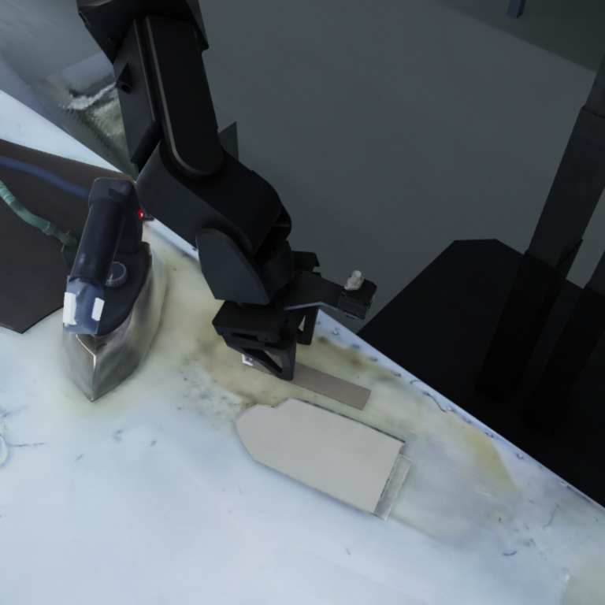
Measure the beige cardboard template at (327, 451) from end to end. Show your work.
Actual size ≈ 14.8 cm
Edge pixels: (242, 415), (388, 478)
Size in the image = √((388 - 242)² + (478 - 415)²) = 159 px
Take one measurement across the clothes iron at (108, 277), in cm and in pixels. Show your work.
Actual size ≈ 20.0 cm
Edge pixels: (94, 181), (123, 381)
Size in the image = √((123 - 94)² + (381 - 181)²) = 202 px
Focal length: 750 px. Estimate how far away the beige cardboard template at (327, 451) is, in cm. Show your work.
Distance from the camera = focal length · actual size / size in the image = 750 · 14.8 / 159 = 69.8 cm
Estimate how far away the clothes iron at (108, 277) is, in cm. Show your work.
Distance from the camera = focal length · actual size / size in the image = 750 · 20.0 / 202 = 74.3 cm
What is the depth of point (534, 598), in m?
0.621
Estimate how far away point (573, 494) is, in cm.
68.0
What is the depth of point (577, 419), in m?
1.296
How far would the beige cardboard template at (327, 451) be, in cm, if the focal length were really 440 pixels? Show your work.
Distance from the camera = focal length · actual size / size in the image = 440 · 14.8 / 159 = 41.0 cm
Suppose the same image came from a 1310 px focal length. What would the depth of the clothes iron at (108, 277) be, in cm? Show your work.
Distance from the camera = focal length · actual size / size in the image = 1310 · 20.0 / 202 = 129.7 cm
